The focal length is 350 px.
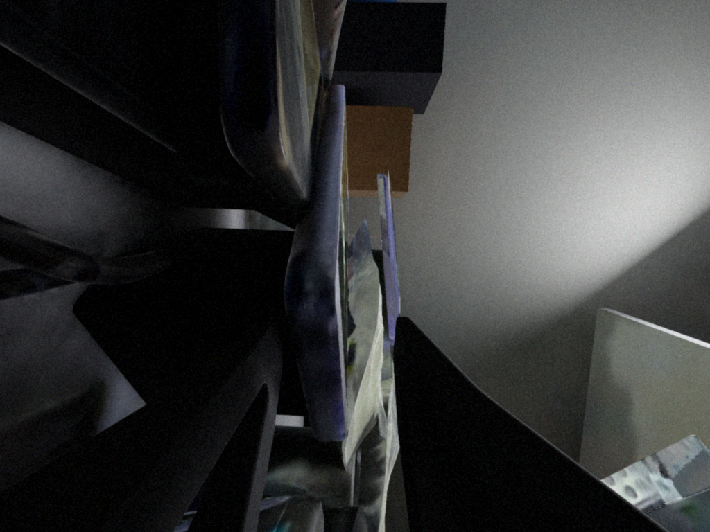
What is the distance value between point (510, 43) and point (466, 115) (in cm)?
13.5

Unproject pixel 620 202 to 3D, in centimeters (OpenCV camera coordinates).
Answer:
(46.4, -11.1, 61.7)

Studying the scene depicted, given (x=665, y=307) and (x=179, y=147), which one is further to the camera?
(x=665, y=307)

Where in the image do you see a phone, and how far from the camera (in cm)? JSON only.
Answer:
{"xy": [307, 287], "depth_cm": 6.8}

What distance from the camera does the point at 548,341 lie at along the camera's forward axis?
652 mm

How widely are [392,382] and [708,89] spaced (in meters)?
0.77

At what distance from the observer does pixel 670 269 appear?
0.63 m

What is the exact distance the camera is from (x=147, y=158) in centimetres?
10.4

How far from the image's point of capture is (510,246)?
636 mm

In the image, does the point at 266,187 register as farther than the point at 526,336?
No

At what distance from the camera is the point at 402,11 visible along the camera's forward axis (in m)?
0.43

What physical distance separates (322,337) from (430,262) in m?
0.59

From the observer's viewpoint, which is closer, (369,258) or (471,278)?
(369,258)

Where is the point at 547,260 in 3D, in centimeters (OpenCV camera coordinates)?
(34.5, -0.9, 63.5)

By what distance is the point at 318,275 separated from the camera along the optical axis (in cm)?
6.9

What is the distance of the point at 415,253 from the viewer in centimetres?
64.7

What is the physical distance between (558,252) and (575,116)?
23.4 centimetres

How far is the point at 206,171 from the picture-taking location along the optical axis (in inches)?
3.01
